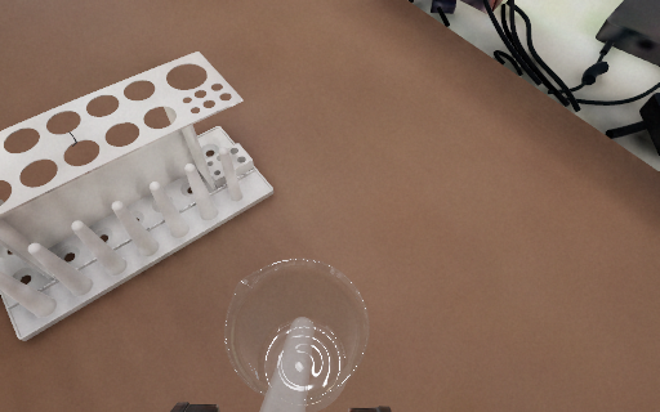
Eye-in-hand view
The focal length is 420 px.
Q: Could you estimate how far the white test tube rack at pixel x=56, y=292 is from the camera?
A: 0.328 meters
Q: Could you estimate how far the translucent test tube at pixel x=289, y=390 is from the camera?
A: 0.167 meters
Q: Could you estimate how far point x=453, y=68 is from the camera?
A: 0.482 meters
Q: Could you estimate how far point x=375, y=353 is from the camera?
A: 0.313 meters
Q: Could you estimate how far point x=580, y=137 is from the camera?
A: 0.423 meters
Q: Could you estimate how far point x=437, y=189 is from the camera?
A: 0.395 meters
